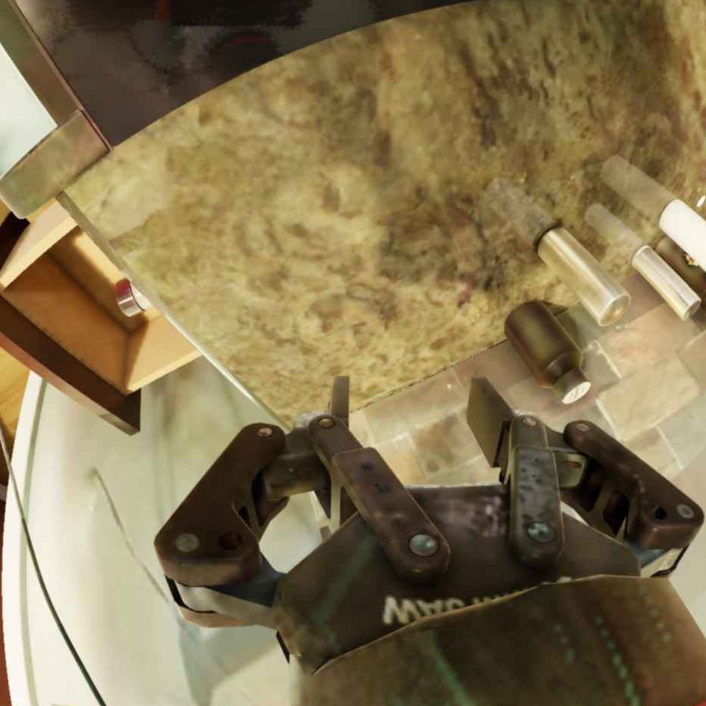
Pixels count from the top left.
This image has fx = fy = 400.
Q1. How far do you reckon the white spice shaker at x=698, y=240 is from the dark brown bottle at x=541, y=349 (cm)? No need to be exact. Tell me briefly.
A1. Straight line: 19cm.

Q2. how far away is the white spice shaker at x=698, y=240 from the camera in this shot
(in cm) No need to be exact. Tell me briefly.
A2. 26cm from the camera.

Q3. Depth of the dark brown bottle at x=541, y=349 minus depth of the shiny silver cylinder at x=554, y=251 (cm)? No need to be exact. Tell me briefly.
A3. 4cm behind.

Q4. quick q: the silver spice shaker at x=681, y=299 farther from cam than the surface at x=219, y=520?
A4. yes

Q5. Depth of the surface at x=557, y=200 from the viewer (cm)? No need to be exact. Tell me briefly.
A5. 25cm from the camera.

